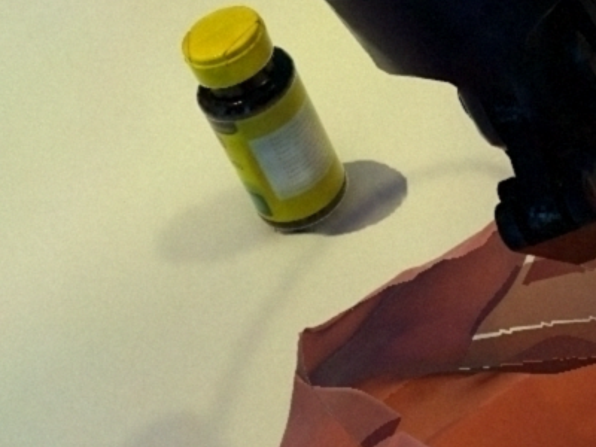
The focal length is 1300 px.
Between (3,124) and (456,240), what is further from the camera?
(3,124)

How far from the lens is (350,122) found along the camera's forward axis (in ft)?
2.28

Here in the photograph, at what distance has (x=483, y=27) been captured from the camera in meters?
0.33

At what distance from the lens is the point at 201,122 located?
0.75 meters

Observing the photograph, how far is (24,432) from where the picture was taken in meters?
0.62

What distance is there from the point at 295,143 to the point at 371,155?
0.07m

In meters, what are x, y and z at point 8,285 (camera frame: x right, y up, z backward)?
(-0.157, -0.033, -0.706)

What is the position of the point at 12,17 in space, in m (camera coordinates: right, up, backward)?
(-0.203, 0.147, -0.924)

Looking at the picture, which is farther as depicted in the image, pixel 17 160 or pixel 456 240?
pixel 17 160

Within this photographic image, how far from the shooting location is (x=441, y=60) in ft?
1.13

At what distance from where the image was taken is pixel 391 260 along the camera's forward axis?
61.1 cm

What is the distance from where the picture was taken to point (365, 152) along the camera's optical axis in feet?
2.21

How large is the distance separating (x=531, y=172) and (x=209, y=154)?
1.284ft

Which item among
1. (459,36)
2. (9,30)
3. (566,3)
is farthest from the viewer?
(9,30)

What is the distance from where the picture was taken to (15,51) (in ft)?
2.91

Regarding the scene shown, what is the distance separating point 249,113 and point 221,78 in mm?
21

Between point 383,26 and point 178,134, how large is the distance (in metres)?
0.42

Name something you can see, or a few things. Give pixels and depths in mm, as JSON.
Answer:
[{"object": "yellow bottle", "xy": [267, 124], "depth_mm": 603}]
